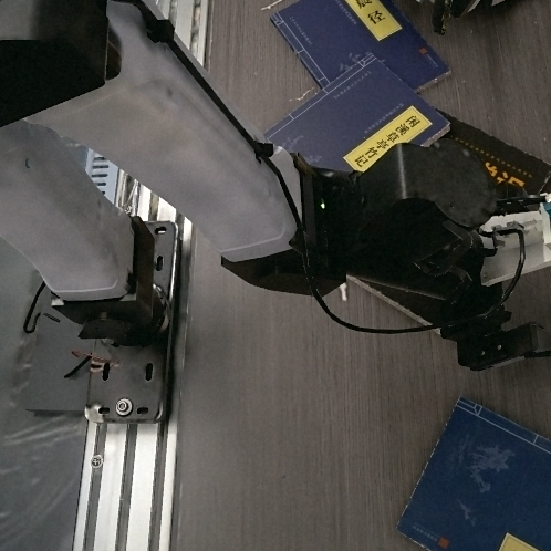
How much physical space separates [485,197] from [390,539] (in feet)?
1.001

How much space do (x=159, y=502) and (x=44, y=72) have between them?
0.432 meters

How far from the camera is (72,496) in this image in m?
0.535

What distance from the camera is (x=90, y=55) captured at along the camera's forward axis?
0.192 m

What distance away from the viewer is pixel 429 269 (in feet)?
1.292

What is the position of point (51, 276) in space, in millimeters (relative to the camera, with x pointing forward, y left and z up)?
(392, 149, -1)

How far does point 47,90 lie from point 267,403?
39.8cm

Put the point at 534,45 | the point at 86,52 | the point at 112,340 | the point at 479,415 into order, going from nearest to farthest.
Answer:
1. the point at 86,52
2. the point at 479,415
3. the point at 112,340
4. the point at 534,45

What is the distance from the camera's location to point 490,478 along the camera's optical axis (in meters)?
0.487

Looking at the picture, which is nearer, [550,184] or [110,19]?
[110,19]

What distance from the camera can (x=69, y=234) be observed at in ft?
1.126

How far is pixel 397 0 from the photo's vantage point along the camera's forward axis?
704mm

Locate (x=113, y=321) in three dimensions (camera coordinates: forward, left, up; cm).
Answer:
(44.5, 12.3, -3.5)

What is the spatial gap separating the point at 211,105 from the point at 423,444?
0.371m

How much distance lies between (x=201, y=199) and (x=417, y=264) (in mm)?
163

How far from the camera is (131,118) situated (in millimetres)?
243

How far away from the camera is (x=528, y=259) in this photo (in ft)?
1.332

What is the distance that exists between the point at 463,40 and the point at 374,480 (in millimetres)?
492

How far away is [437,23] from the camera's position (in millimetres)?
519

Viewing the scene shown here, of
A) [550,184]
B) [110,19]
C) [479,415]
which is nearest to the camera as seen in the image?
[110,19]

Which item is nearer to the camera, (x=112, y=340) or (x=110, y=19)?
(x=110, y=19)

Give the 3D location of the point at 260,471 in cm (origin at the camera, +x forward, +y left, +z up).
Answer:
(52.5, 1.3, -17.8)
